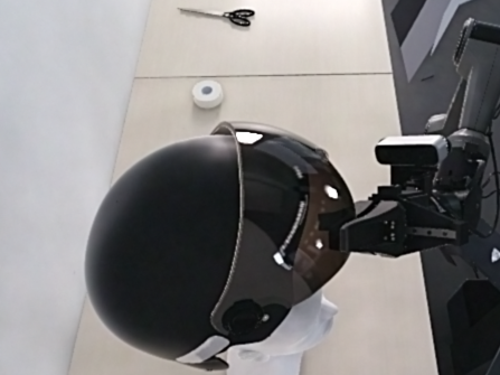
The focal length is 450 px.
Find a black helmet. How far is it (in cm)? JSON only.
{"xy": [234, 215], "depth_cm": 36.5}
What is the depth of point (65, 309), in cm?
83.3
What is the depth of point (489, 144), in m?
0.57
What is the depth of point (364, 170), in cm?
105.4
